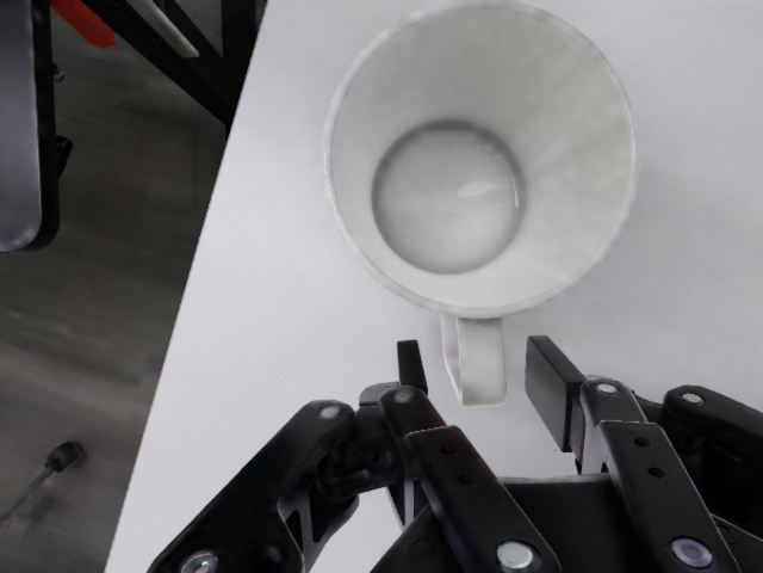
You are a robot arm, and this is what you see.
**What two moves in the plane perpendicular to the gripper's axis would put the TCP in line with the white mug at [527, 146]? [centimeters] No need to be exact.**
Move 3cm right and 7cm up.

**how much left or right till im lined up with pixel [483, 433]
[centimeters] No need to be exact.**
From here, 2cm right.

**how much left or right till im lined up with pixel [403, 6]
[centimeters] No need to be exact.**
From here, 2cm left.

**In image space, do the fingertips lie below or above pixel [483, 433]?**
The fingertips appear above pixel [483, 433] in the picture.

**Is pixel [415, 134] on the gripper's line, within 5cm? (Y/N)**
N.

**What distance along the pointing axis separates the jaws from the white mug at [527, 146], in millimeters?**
Approx. 54mm.

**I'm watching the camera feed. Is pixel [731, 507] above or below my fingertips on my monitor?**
Pixel [731, 507] appears below the fingertips in the picture.

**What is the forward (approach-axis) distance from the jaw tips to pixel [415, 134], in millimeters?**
Estimated 75mm.

